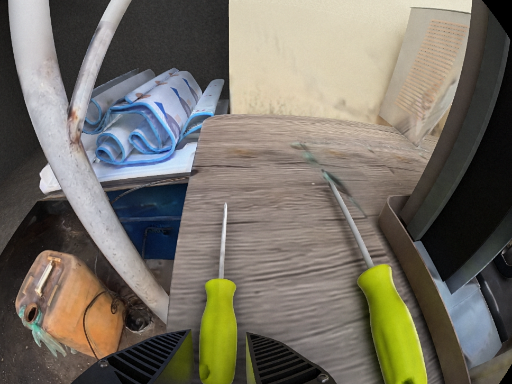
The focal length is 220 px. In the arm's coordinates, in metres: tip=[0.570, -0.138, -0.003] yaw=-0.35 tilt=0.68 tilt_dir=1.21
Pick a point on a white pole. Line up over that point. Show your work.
White pole: at (44, 76)
Spot straight below the gripper: (221, 357)
Offset right in the image ≈ -0.275 m
Offset up in the image ≈ 0.244 m
Image right, in the arm's axes = (cos(yaw), sin(yaw)) = (cos(-0.35), sin(-0.35)) = (0.939, -0.343)
Image up, in the arm's axes = (-sin(yaw), cos(yaw)) = (0.343, 0.939)
Move = offset right · image right + offset up · image up = -0.275 · (0.939, -0.343) + 0.244 · (0.343, 0.939) = (-0.175, 0.323) m
Goal = tip + move = (0.570, -0.138) + (-0.175, 0.323) = (0.395, 0.185) m
Distance to move = √((-0.175)² + 0.323²) = 0.367 m
Lined up before the move (within 0.02 m)? 0.367 ≥ 0.02, so no
